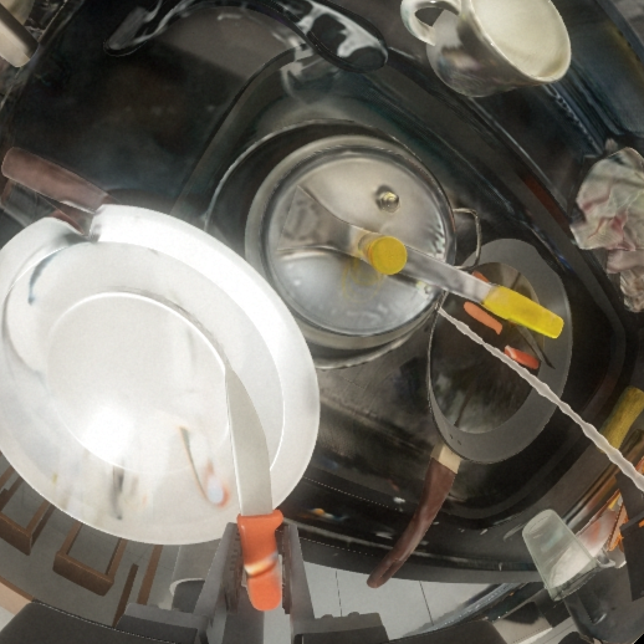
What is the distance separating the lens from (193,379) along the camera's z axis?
19.7 centimetres

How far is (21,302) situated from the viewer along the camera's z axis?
14.7cm

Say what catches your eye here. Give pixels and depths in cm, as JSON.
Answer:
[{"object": "dish cloth", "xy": [634, 193], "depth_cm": 17.8}, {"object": "mug", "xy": [489, 49], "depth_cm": 11.2}, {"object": "pressure cooker lid", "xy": [313, 203], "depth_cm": 21.5}, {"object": "drinking glass", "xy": [547, 535], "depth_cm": 33.2}, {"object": "orange cutlery handle", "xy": [256, 532], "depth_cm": 12.3}]

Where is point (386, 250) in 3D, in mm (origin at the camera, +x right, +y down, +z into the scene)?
(36, -39, 184)

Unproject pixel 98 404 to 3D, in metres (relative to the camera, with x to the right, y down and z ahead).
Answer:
(-0.150, 0.059, 0.189)

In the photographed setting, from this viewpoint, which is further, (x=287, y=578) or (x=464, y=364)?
(x=464, y=364)

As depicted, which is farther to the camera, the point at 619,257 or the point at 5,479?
the point at 5,479

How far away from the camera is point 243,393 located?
111 mm

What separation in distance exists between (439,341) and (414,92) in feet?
0.838

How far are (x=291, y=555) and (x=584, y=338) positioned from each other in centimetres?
51.6

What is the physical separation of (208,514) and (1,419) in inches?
6.69

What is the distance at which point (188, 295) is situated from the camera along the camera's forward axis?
172 mm

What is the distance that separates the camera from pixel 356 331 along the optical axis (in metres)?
0.269

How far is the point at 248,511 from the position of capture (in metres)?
0.123

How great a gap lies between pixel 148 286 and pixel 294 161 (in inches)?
5.28

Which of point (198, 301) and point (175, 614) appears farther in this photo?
point (198, 301)

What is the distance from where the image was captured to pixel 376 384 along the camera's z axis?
0.438m

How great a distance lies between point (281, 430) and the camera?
195mm
